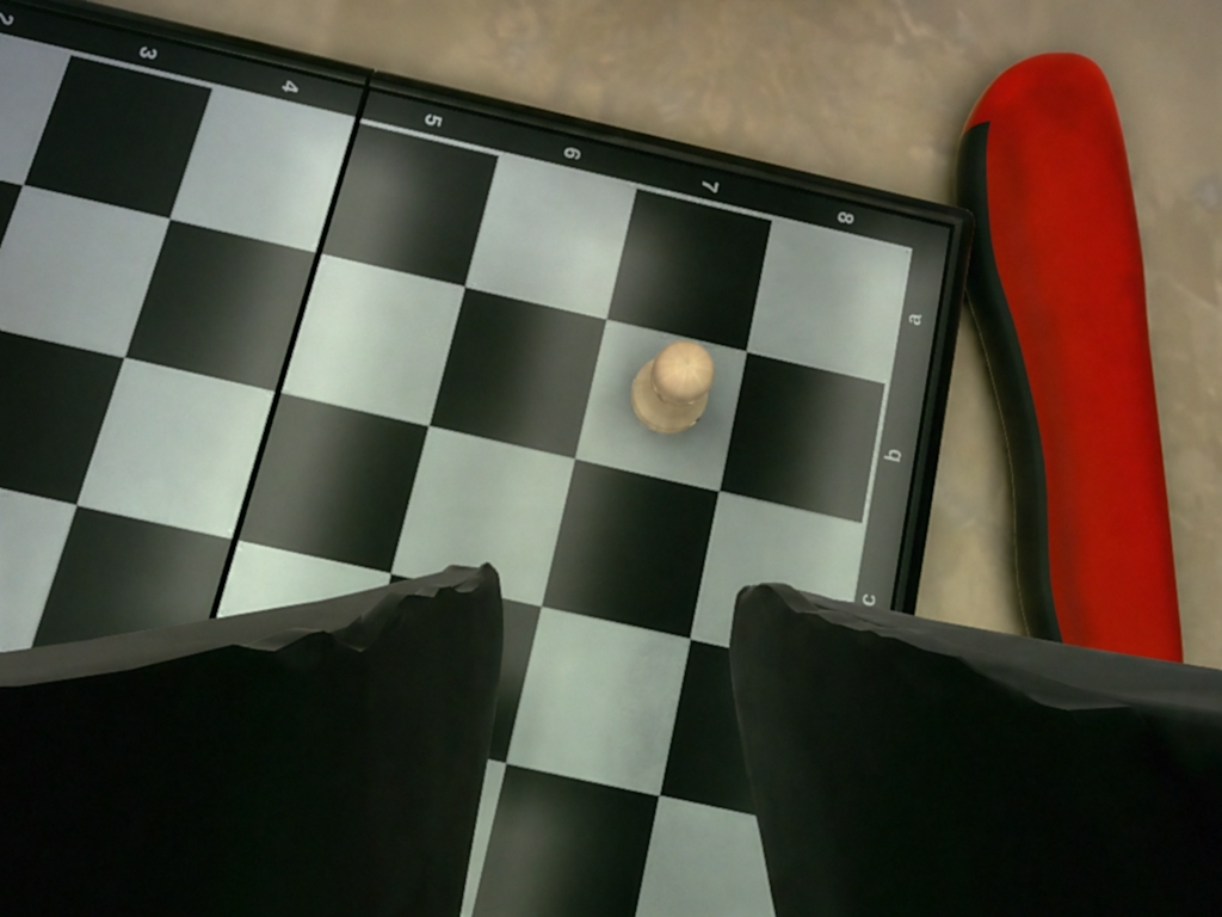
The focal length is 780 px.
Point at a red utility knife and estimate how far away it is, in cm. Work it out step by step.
Position in the image: (1080, 543)
Endpoints: (990, 373), (1151, 353)
Size in the image = sqrt((1151 - 990)**2 + (373 - 353)**2) = 162 px
Physical size ~ 3.6 cm
Distance = focal length * physical size / size in the image = 780 * 3.6 / 162 = 17.3 cm
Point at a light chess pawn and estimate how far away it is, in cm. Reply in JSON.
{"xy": [673, 394], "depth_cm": 14.3}
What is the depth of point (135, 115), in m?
0.171
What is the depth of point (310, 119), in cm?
17.3
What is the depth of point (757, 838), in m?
0.157
